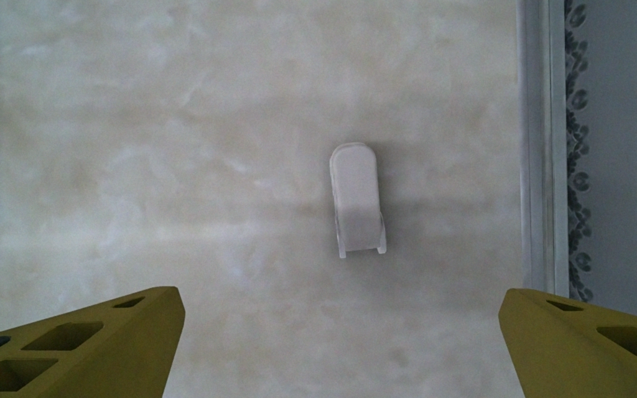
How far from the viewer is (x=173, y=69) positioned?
0.692 ft

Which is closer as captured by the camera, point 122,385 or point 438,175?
point 122,385

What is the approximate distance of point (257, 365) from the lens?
0.216 m

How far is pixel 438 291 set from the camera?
20.9 cm

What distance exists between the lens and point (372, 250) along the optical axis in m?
0.210

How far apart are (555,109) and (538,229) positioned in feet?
0.304

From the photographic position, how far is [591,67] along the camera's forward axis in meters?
0.224

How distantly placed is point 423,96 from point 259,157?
0.368 ft

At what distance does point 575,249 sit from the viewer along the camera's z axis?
0.248 m

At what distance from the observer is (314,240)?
211 mm

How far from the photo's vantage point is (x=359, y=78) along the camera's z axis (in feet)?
0.675

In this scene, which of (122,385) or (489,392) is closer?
(122,385)

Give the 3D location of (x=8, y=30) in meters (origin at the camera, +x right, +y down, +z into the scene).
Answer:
(-0.207, -0.112, 0.215)

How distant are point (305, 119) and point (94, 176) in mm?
147

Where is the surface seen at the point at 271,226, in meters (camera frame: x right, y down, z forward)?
(-0.031, 0.018, 0.212)

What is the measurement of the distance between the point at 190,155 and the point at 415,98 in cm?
15.1

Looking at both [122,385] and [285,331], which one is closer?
[122,385]
